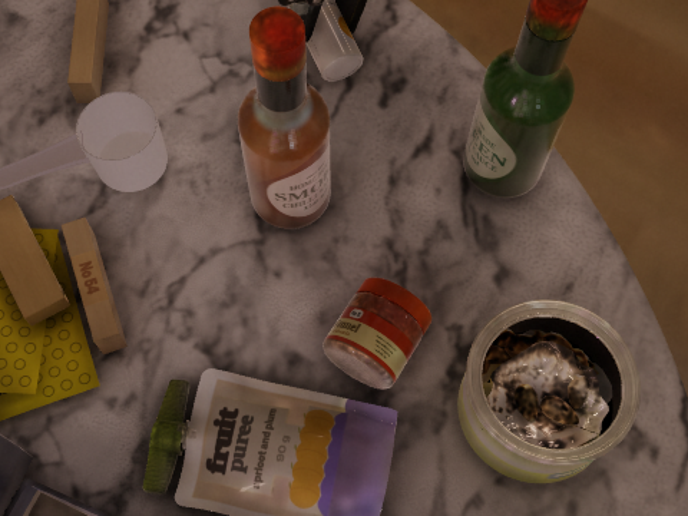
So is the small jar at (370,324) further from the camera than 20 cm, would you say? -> yes
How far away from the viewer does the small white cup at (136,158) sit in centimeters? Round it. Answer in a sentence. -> The camera is 59 cm from the small white cup at (136,158).
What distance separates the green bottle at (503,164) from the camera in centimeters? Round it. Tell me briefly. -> 59 cm from the camera.
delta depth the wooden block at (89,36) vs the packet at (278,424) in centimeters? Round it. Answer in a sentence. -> The wooden block at (89,36) is farther by 9 cm.
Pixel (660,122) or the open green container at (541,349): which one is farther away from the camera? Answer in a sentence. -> Pixel (660,122) sits farther back.
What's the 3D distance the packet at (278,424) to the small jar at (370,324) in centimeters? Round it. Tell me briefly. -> Best guess: 7 cm.
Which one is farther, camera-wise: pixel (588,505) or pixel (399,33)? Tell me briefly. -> Farther: pixel (399,33)
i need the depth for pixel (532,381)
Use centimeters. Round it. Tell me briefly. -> Roughly 55 cm from the viewpoint.
